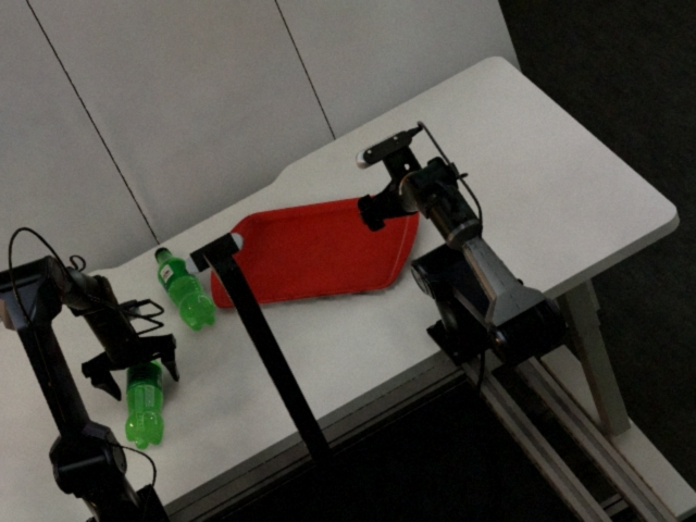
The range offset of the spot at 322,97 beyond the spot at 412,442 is 0.70 m.
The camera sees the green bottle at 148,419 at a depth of 2.68 m.
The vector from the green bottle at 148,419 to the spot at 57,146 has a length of 0.61 m.
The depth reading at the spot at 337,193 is 3.08 m.
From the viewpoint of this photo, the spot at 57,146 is 3.00 m away.
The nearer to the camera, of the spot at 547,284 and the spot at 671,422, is the spot at 547,284.
